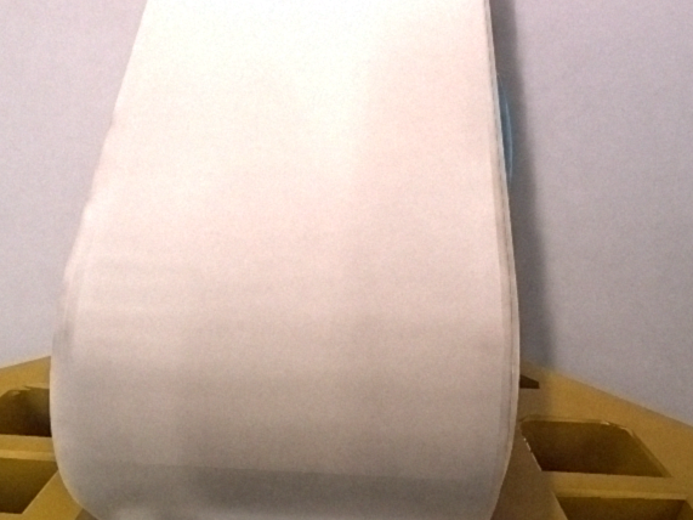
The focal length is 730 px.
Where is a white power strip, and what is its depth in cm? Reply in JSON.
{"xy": [221, 356], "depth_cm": 4.1}
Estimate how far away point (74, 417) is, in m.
0.041
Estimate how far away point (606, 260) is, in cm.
13.0
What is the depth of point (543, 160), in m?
0.141
